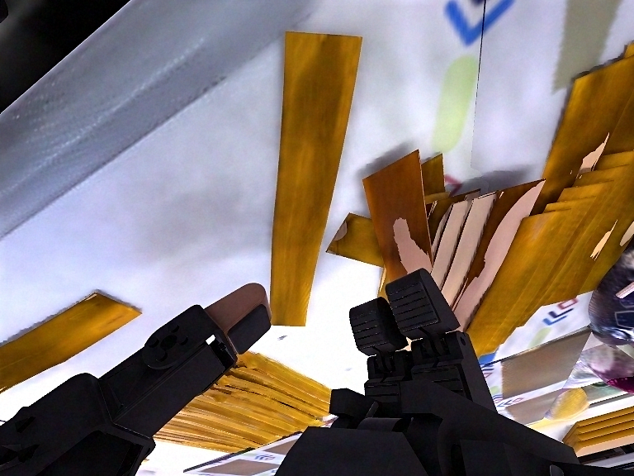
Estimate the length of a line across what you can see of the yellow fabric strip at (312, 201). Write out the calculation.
Real size ≈ 18.9 cm
Edge pixels: (304, 326), (323, 33)
Apparent size = √((323 − 304)² + (326 − 33)²) = 294 px
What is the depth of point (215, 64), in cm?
9.7
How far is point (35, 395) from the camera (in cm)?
22.1
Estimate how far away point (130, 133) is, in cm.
10.7
